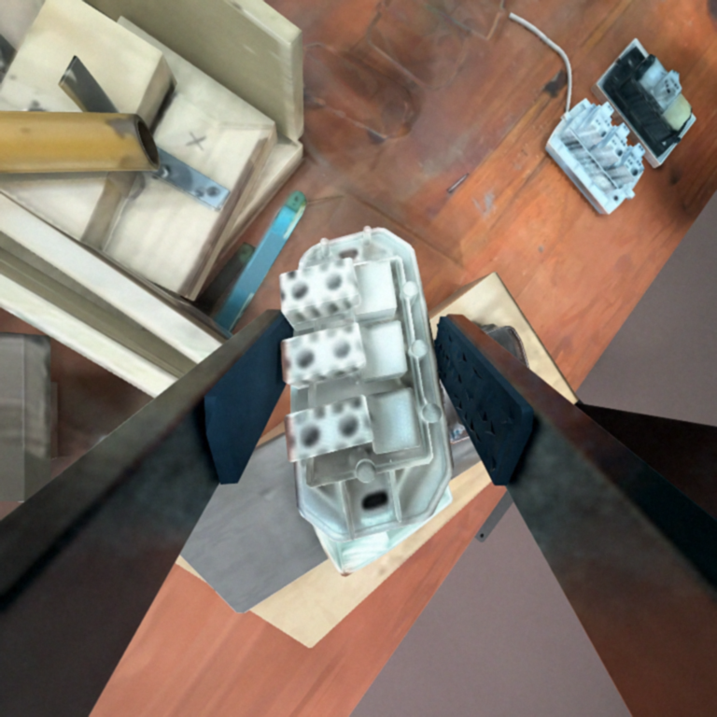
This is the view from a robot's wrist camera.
how far is the white wire off the gripper line vertically in the hand cam
up: 18.9 centimeters

Sideways distance, fingertips to the white wire?
right: 22.6 centimeters

distance left right from fingers to the flat blue bar at 258,272?
left: 9.4 centimeters

Where is the white electrical fitting at 582,128 left-right relative to the gripper fingers, and how far?
right: 22.2 centimeters

